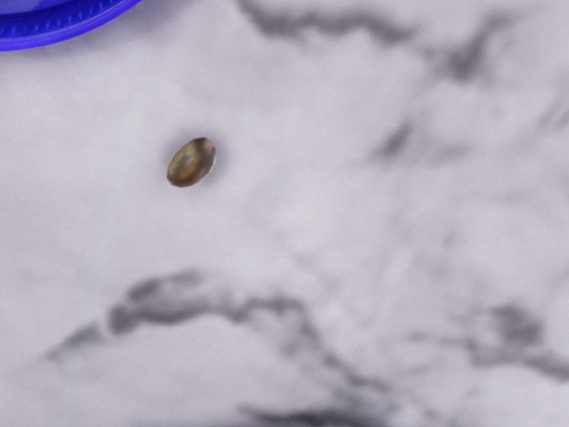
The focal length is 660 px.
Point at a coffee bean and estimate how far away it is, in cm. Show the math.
Location: (184, 175)
Edge pixels: (170, 184), (212, 142)
Size in pixels = √((212 - 170)² + (184 - 142)²) = 59 px
Real size ≈ 1.1 cm
Distance = focal length · real size / size in pixels = 660 · 1.1 / 59 = 12.3 cm
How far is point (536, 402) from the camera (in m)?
0.15
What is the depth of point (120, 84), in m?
0.12
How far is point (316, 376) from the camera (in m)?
0.14
